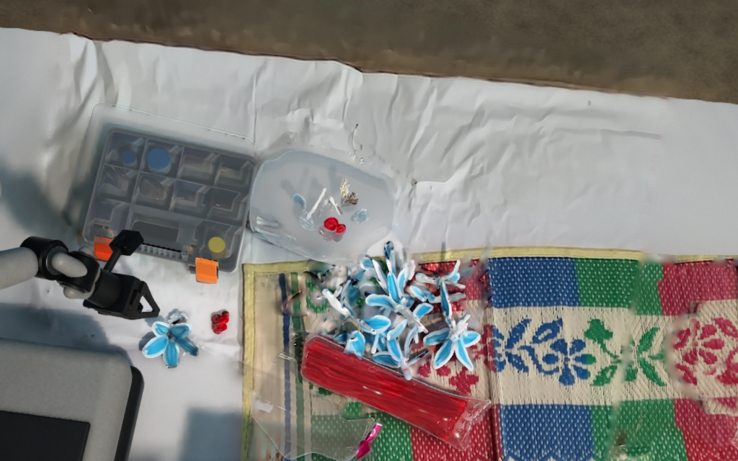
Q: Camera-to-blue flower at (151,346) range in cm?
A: 242
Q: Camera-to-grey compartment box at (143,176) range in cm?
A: 254
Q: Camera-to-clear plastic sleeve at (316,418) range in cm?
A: 237
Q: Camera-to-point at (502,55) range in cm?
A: 276
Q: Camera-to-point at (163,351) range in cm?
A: 241
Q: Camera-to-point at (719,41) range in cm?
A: 279
